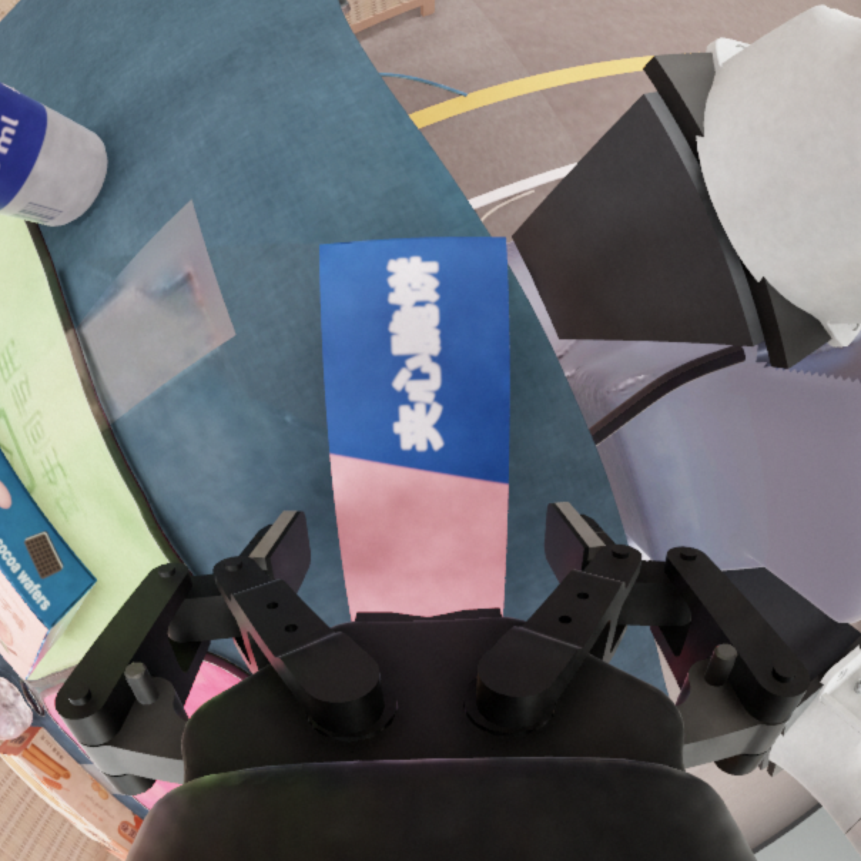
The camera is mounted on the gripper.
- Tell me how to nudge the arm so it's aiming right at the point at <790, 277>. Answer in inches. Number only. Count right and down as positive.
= (+6.7, -4.2)
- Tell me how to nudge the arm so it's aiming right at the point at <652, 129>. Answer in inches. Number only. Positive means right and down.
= (+4.5, -7.2)
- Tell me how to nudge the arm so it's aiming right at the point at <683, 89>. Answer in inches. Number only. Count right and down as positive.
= (+4.8, -7.8)
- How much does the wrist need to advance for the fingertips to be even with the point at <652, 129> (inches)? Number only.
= 1.7
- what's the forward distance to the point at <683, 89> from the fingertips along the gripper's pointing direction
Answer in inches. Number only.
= 0.8
